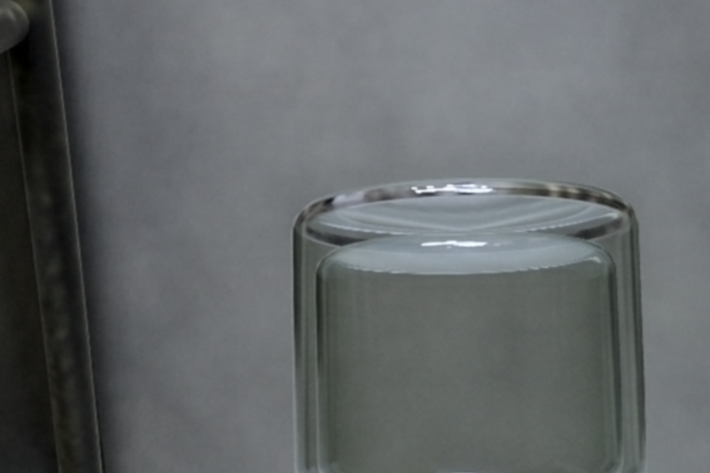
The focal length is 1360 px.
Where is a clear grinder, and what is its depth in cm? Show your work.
Pixel: (431, 461)
Opposite edges: (294, 456), (647, 447)
Size in pixels = sqrt((647 - 294)**2 + (456 - 447)**2) = 353 px
Physical size ~ 4.4 cm
Depth = focal length * physical size / size in pixels = 1360 * 4.4 / 353 = 17.0 cm
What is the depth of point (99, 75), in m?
0.230
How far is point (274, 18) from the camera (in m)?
0.221
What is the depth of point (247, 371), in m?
0.252
